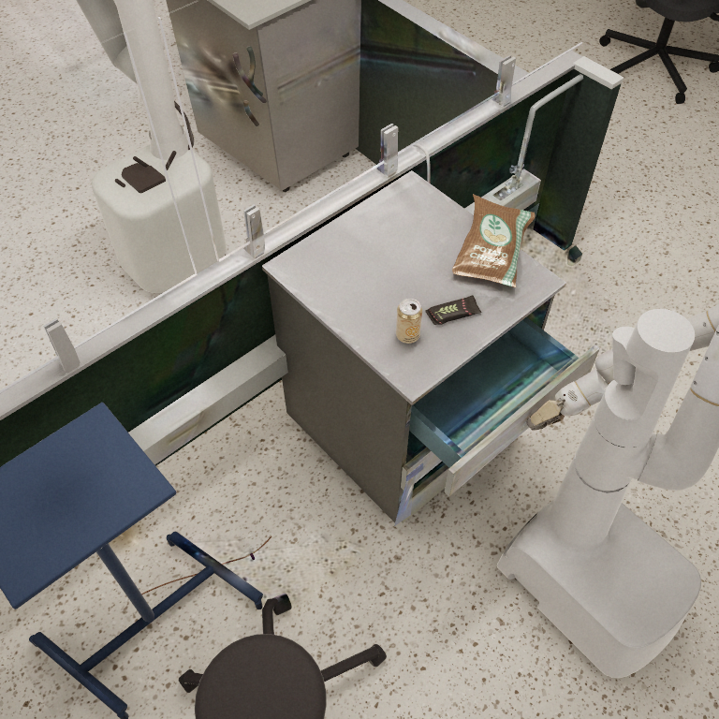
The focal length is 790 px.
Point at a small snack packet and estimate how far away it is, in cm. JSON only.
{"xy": [448, 310], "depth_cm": 215.5}
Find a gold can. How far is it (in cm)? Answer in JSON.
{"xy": [411, 330], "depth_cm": 205.8}
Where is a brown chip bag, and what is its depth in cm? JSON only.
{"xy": [485, 241], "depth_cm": 223.4}
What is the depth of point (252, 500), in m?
2.763
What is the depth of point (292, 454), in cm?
286.9
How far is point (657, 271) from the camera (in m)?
3.384
